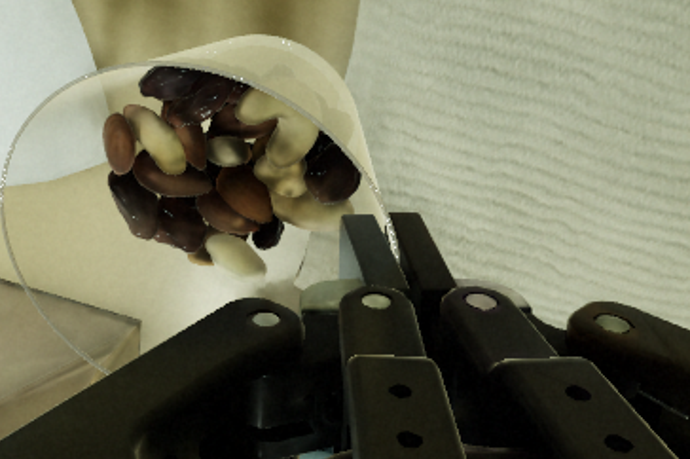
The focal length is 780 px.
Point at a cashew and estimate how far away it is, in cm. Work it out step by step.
Location: (169, 160)
Edges: (132, 104), (183, 170)
Span in pixels = √((183 − 132)² + (170 − 104)²) = 83 px
Physical span ≈ 2.1 cm
Distance from the camera = focal length × physical span / span in pixels = 780 × 2.1 / 83 = 19.7 cm
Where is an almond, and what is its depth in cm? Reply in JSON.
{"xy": [120, 145], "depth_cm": 18.6}
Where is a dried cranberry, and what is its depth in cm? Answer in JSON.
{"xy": [196, 110], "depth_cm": 17.8}
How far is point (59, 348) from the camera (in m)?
0.348
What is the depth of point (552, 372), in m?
0.098
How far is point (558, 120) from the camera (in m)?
0.265
